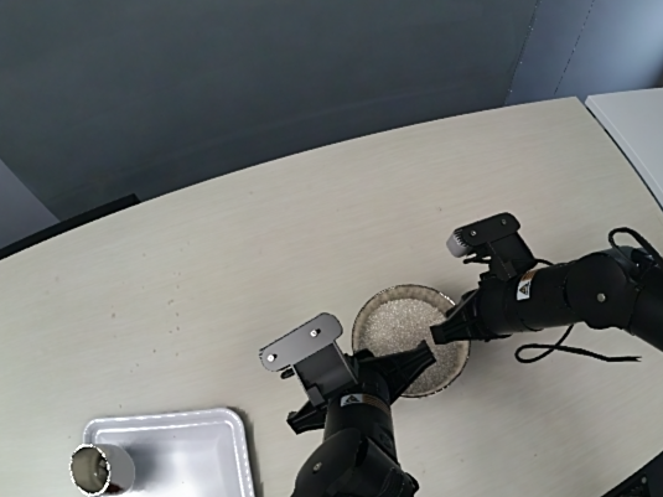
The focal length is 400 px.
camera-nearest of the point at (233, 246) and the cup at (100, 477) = The cup at (100, 477)
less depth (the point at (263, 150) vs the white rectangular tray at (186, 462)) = The white rectangular tray at (186, 462)
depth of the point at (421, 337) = 48.9 cm
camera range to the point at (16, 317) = 58.9 cm
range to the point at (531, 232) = 61.4 cm
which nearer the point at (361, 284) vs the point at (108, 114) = The point at (361, 284)
